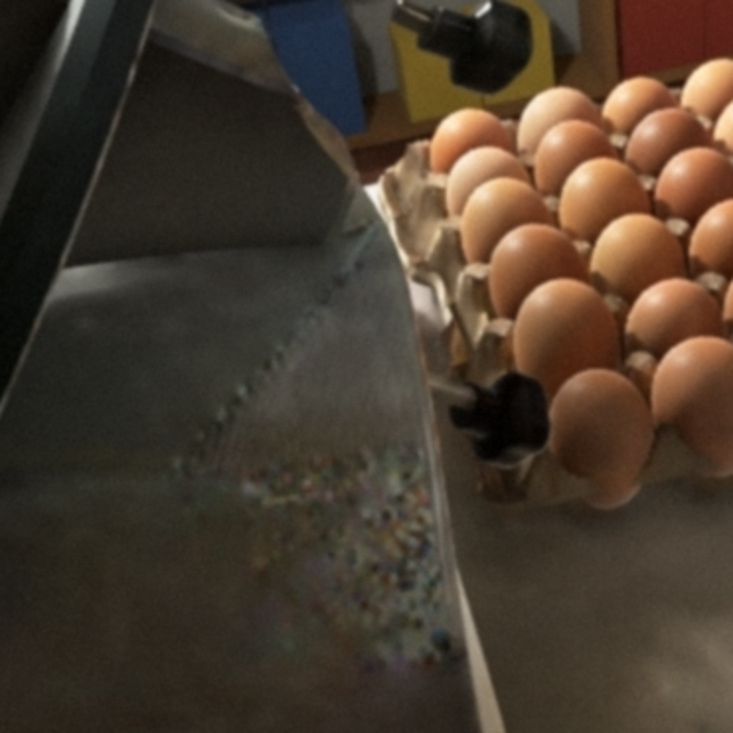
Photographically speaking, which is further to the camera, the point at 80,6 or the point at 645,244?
the point at 645,244

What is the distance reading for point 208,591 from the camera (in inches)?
12.97

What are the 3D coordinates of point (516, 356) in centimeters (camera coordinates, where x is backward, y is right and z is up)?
(-58.5, 6.3, 0.4)

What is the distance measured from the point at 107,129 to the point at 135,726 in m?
0.140

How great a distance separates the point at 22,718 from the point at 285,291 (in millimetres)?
116

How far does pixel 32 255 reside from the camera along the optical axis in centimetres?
26.6

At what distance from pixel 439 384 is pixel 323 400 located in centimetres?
9.1

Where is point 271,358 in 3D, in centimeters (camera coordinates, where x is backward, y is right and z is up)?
(-34.3, -2.3, 0.2)

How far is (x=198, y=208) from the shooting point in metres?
0.347

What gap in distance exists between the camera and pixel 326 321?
34.7cm

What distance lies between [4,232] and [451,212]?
1.464ft

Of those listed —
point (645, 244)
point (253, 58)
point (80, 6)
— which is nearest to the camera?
point (80, 6)

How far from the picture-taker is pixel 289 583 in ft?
1.086

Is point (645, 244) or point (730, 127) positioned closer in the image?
point (645, 244)

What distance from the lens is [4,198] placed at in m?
0.274

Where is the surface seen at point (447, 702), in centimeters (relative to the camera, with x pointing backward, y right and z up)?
(-33.7, 1.9, -8.0)

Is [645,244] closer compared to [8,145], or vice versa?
[8,145]

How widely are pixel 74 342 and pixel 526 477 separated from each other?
0.242 metres

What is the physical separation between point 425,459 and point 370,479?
14 mm

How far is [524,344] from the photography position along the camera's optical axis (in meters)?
0.576

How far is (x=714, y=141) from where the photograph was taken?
0.709 metres

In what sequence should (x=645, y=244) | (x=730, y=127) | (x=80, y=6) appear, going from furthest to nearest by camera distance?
(x=730, y=127) → (x=645, y=244) → (x=80, y=6)

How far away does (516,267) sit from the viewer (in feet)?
1.991
